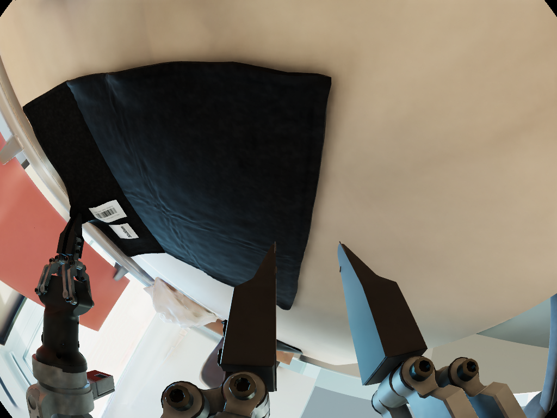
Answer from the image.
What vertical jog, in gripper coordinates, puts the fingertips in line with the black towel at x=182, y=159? The up/down move of the end effector in its own frame that lines it up with the black towel at x=182, y=159 is 23 millimeters up.
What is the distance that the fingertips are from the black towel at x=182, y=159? The distance separating the black towel at x=182, y=159 from the fingertips is 103 millimeters.
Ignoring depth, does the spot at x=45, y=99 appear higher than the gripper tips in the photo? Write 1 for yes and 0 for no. 1.
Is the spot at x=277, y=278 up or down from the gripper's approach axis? In the gripper's frame, pointing straight at the spot at x=277, y=278 requires the gripper to move down.
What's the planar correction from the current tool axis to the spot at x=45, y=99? To line the gripper up with the spot at x=45, y=99 in its own frame, it should move 246 millimeters to the left and 98 millimeters up.
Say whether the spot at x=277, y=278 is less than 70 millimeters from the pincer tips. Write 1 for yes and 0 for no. 0
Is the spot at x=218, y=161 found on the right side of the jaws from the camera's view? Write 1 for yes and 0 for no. 0
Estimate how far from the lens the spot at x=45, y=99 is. The spot at x=45, y=99 appears at a camera distance of 130 millimeters.
